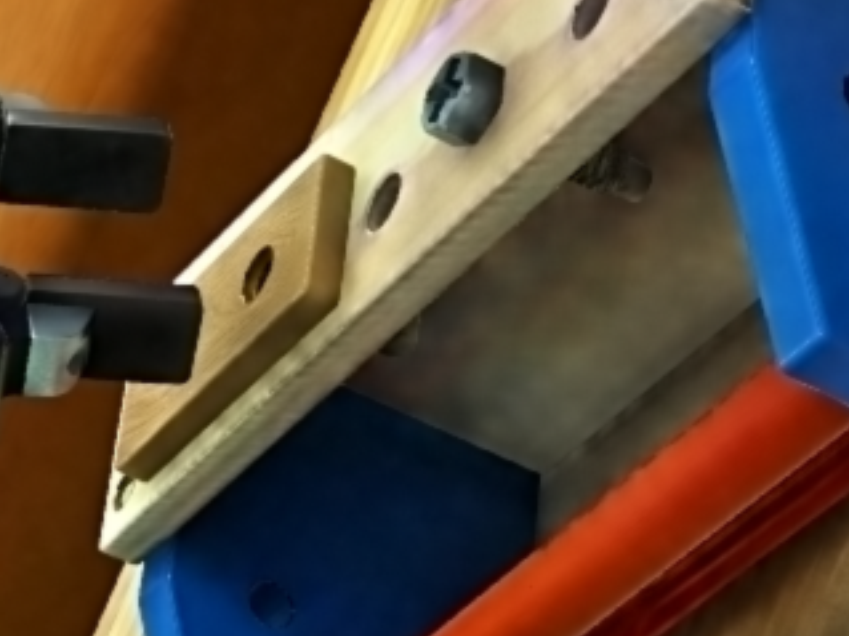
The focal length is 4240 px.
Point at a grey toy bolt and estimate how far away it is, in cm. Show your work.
Pixel: (469, 102)
Opposite edges: (442, 140), (484, 57)
Span in pixels = sqrt((484 - 442)^2 + (140 - 57)^2) = 93 px
Real span: about 2.0 cm
Depth = focal length * real span / span in pixels = 4240 * 2.0 / 93 = 91.2 cm
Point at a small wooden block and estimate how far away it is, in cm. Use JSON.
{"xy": [256, 302], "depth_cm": 94.4}
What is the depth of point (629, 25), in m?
0.846
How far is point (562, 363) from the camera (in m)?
1.028
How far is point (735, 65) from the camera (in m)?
0.824
